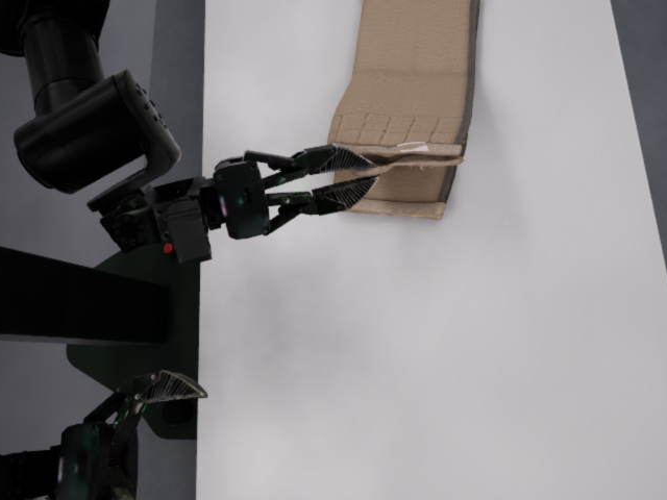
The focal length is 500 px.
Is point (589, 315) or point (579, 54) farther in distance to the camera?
point (579, 54)

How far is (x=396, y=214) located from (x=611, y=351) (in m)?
0.296

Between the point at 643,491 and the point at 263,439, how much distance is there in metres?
0.441

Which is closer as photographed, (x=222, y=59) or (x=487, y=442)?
(x=487, y=442)

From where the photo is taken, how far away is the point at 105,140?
46.8 cm

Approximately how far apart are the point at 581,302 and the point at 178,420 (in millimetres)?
942

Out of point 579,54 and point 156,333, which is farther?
point 156,333

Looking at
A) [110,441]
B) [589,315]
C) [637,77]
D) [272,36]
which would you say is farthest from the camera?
[637,77]

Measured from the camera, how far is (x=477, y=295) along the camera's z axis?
61.0cm

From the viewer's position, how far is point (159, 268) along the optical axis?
1.320m

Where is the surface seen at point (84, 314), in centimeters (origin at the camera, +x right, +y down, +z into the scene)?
(-50.6, 13.1, 102.4)

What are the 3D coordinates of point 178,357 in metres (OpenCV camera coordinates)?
(-0.384, 0.268, 1.244)

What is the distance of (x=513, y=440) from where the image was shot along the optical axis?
56.4 cm

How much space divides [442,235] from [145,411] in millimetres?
951

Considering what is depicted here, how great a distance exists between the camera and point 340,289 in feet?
2.191

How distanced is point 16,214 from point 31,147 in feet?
5.810

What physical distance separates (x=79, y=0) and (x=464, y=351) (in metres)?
0.605

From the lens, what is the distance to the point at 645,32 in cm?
139.8

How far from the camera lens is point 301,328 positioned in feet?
2.207

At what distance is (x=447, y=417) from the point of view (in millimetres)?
591

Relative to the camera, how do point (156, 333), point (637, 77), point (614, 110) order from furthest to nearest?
1. point (637, 77)
2. point (156, 333)
3. point (614, 110)

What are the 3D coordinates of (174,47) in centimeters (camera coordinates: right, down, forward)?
(-60.4, -77.1, 190.8)

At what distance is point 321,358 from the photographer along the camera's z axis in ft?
2.149
